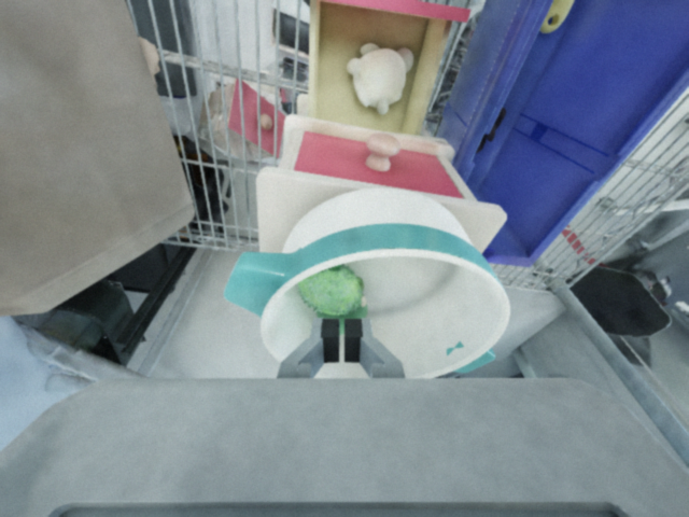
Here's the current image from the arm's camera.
Q1. Depth difference? the pale toy at pixel x=375, y=91 vs. the spot at pixel x=660, y=470.
[a] 700 mm
[b] 371 mm
[c] 196 mm
A1. [c]

Q2. Along the viewing direction, how far away is the spot at pixel x=57, y=474?
[a] 47 mm
[b] 111 mm
[c] 72 mm
A2. [c]

Q3. What's the camera depth reading for the spot at pixel x=338, y=234?
[a] 111 mm
[b] 197 mm
[c] 62 mm
A3. [a]

Q4. What distance separates the spot at pixel x=449, y=461 from the pale toy at pixel x=375, y=91?
[a] 127 mm
[b] 195 mm
[c] 301 mm
A4. [c]

Q5. Which would the camera see as farther away: the spot at pixel x=449, y=461 or the spot at pixel x=479, y=309?
[a] the spot at pixel x=449, y=461
[b] the spot at pixel x=479, y=309
A5. [b]

Q6. please estimate depth for the spot at pixel x=457, y=353
[a] 165 mm
[b] 277 mm
A6. [a]

Q7. Work out how far the spot at pixel x=57, y=455 is from the camera's viewpoint.
[a] 24 mm
[b] 76 mm
[c] 43 mm
A7. [b]

